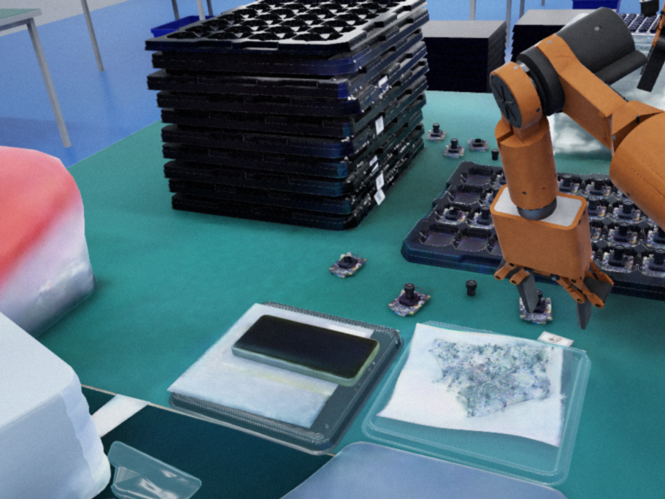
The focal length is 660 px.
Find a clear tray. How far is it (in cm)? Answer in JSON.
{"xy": [417, 399], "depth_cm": 71.7}
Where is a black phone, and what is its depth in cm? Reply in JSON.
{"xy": [314, 354], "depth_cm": 76.4}
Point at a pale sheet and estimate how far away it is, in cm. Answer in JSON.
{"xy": [257, 393], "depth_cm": 73.0}
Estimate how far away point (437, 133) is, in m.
1.41
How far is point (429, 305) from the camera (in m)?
0.88
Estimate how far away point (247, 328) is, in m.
0.84
